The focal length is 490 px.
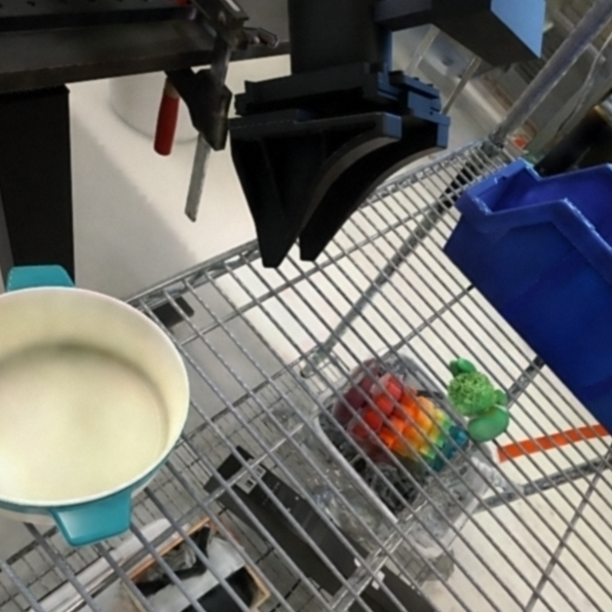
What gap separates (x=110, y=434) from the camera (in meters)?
0.309

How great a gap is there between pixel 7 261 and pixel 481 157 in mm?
658

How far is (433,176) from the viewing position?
6.618ft

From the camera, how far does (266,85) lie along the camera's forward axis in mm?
291

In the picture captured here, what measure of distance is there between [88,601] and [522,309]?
0.453m

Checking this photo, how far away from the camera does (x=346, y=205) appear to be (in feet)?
1.115

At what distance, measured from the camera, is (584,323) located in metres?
0.461

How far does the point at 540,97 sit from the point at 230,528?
0.909 m

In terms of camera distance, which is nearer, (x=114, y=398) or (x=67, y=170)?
(x=114, y=398)

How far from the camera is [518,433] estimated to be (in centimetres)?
143.1

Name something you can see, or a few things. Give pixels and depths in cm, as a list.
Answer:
- blue plastic bin (610, 311): 43.8 cm
- white bowl (83, 393): 31.9 cm
- green toy (463, 392): 41.5 cm

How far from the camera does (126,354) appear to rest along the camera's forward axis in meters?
0.336

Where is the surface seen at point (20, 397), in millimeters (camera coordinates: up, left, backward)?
(-57, 172, -304)

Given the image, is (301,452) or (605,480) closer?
(301,452)

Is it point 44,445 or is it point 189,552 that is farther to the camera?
point 189,552

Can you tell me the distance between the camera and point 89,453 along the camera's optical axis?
298mm

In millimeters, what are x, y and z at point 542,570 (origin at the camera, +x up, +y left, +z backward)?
(-219, -197, -369)

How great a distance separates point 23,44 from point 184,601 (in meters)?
0.567
